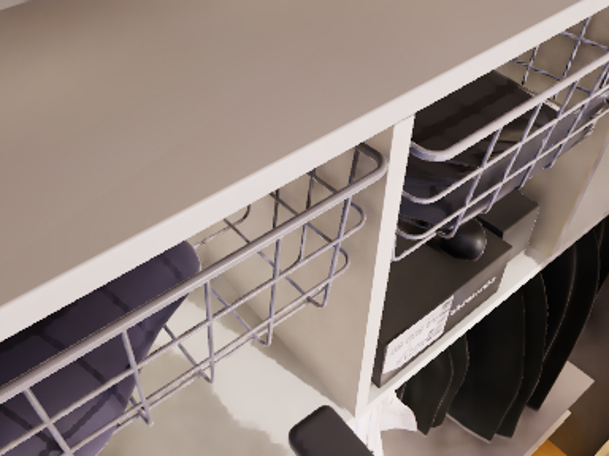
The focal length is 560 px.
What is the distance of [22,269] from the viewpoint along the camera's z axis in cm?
24.5

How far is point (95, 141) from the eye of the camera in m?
0.312

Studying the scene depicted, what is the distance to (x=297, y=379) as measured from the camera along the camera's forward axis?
672 mm

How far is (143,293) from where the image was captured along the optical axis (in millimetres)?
421

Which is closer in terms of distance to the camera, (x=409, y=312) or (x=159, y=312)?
(x=159, y=312)

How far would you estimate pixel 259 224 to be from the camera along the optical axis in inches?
23.24

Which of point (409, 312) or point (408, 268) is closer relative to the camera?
point (409, 312)

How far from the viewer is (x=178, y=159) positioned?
0.300 meters

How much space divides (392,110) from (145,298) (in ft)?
0.753

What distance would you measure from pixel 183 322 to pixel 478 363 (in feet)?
2.982

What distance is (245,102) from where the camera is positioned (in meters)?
0.339

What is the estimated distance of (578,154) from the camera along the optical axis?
27.39 inches

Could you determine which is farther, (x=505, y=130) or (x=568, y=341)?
(x=568, y=341)

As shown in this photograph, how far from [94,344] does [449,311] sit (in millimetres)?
492

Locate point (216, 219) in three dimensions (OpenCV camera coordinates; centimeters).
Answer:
(-4.6, -0.5, 29.0)

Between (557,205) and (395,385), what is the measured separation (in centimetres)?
32.1

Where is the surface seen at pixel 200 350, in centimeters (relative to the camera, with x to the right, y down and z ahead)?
(-13.2, 15.5, 69.7)
